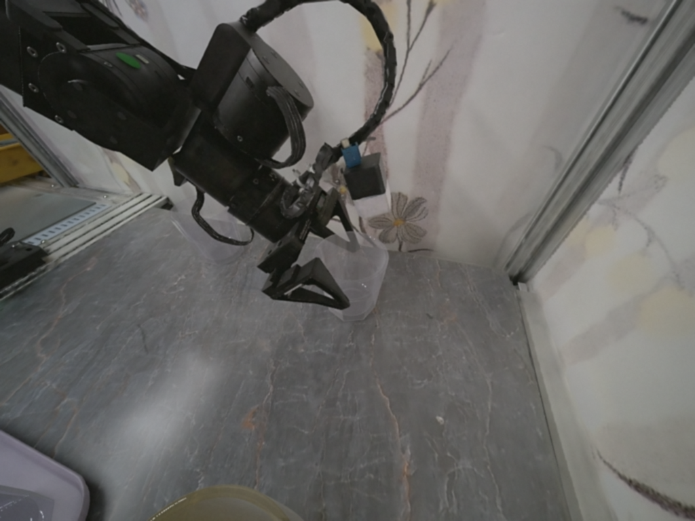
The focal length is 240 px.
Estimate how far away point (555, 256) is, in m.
0.330
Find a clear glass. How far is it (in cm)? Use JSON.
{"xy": [351, 271], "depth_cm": 33.0}
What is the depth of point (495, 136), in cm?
29.0
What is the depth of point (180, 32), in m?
0.317
